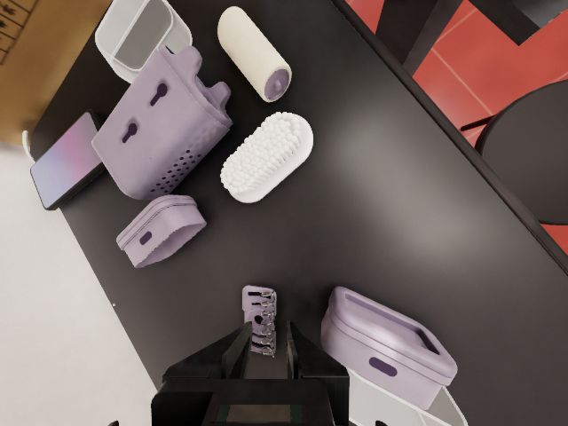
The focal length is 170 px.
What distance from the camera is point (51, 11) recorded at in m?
0.176

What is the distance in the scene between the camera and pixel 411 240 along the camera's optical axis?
13.0 centimetres

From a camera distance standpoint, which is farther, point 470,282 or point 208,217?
point 208,217

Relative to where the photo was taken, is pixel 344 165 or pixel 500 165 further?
pixel 500 165

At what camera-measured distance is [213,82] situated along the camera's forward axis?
0.541 feet

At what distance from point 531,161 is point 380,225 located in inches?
21.97

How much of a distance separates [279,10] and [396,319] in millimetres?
270

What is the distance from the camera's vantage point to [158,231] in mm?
141

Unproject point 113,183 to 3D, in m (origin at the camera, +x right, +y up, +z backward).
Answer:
(-0.209, 0.036, -0.207)

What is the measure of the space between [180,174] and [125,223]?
0.115 meters

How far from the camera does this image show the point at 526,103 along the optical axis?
0.380m

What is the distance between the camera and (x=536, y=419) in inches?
4.61

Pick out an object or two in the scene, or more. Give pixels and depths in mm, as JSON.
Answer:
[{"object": "phone", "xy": [61, 164], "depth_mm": 216}, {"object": "cream lint roller", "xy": [273, 74], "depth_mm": 123}, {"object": "white brush", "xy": [283, 138], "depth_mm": 125}, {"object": "purple end cap", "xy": [177, 215], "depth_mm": 143}]

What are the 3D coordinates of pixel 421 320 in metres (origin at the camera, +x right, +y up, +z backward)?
(0.106, -0.084, -0.131)

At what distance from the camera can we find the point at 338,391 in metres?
0.074

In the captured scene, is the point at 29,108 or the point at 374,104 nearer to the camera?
the point at 374,104

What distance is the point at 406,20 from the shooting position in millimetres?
181

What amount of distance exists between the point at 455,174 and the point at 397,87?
0.077 metres
